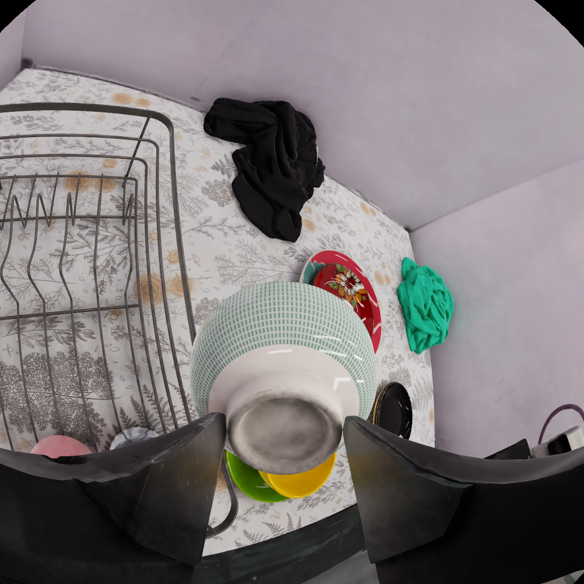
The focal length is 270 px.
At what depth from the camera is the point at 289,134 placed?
0.436 meters

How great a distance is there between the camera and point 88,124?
0.279 m

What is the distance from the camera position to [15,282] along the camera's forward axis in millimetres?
186

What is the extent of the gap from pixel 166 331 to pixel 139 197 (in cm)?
18.3

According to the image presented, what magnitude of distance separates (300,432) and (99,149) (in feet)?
1.389

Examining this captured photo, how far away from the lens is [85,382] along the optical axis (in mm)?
213

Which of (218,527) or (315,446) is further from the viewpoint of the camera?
(218,527)

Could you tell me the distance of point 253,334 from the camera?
115 mm

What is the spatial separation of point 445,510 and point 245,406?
3.14 inches

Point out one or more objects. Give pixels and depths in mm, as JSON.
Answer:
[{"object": "green cloth", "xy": [432, 304], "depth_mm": 633}, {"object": "black cloth", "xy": [277, 134], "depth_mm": 441}, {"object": "dish rack", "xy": [184, 277], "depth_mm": 206}, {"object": "pale green bowl", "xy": [296, 349], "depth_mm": 111}]

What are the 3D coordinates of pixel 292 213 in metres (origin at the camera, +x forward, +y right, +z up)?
(0.456, 0.001, 0.135)

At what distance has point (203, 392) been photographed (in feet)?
0.384

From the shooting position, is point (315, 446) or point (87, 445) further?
point (87, 445)

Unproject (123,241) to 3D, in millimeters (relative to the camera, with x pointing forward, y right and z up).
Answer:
(284, -202, 64)

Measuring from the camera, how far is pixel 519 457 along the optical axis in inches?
6.92

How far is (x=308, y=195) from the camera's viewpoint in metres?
0.519

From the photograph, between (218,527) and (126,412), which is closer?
(218,527)

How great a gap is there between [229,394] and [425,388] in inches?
27.20
